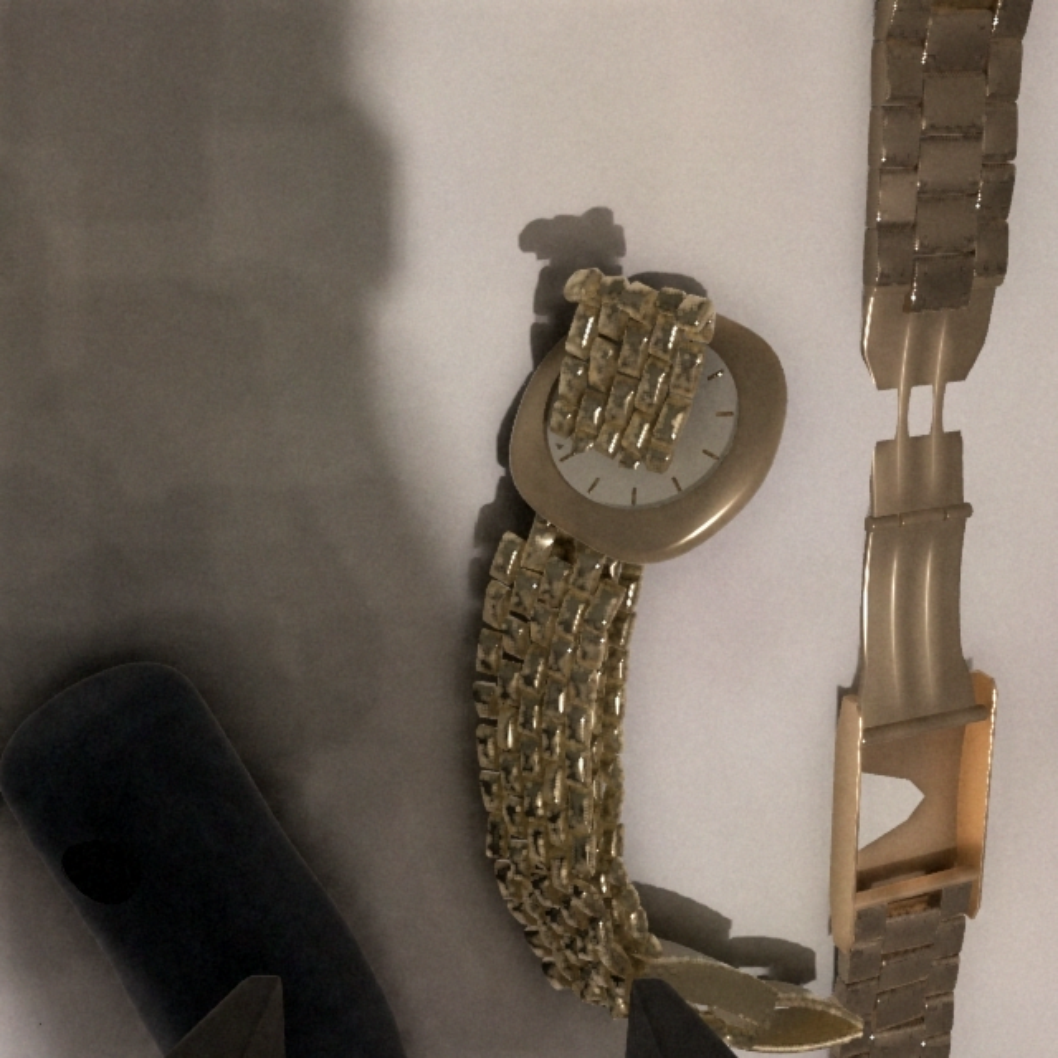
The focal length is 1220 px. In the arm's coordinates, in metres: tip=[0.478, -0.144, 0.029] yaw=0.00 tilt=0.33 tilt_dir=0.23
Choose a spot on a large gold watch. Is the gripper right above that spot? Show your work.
Large gold watch: pixel (931, 728)
Going straight down, the gripper lands at: (330, 763)
Offset right in the picture ≈ 0.092 m
Offset up in the picture ≈ -0.005 m, after correcting for the viewing angle (in raw pixels, the point is above the landing spot)
Picture right, in the arm's axes = (cos(yaw), sin(yaw)) = (cos(0.00), sin(0.00)) = (1.000, 0.000)
Picture up, in the arm's axes = (-sin(yaw), cos(yaw)) = (0.000, 1.000)
Move = offset right × picture right + offset up × picture up = 0.092 × (1.000, 0.000) + (-0.005) × (0.000, 1.000) = (0.092, -0.005) m
New position = tip + move = (0.478, -0.144) + (0.092, -0.005) = (0.570, -0.149) m
Distance to move = √(0.092² + (-0.005)²) = 0.092 m
Lined up (within 0.02 m)? 0.092 ≥ 0.02, so no
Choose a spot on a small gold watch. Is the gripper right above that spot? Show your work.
Small gold watch: pixel (624, 458)
Going straight down, the gripper lands at: (330, 763)
Offset right in the picture ≈ 0.033 m
Offset up in the picture ≈ 0.043 m
Picture right, in the arm's axes = (cos(yaw), sin(yaw)) = (cos(0.00), sin(0.00)) = (1.000, 0.000)
Picture up, in the arm's axes = (-sin(yaw), cos(yaw)) = (0.000, 1.000)
Move = offset right × picture right + offset up × picture up = 0.033 × (1.000, 0.000) + 0.043 × (0.000, 1.000) = (0.033, 0.043) m
New position = tip + move = (0.478, -0.144) + (0.033, 0.043) = (0.511, -0.101) m
Distance to move = √(0.033² + 0.043²) = 0.054 m
Lined up (within 0.02 m)? 0.054 ≥ 0.02, so no
